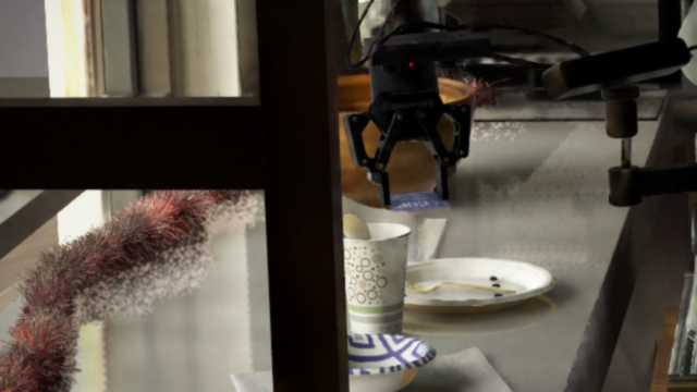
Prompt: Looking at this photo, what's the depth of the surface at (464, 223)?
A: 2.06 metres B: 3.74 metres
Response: B: 3.74 metres

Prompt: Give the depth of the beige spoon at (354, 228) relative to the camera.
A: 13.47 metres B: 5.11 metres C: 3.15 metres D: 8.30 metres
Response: C: 3.15 metres

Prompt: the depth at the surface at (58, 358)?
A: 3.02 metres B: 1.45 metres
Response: A: 3.02 metres

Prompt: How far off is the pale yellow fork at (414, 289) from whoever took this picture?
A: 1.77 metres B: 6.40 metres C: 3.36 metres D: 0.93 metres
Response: C: 3.36 metres

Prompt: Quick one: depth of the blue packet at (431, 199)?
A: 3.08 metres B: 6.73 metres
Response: A: 3.08 metres

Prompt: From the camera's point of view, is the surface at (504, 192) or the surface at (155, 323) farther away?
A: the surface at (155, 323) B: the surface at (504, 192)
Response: B: the surface at (504, 192)

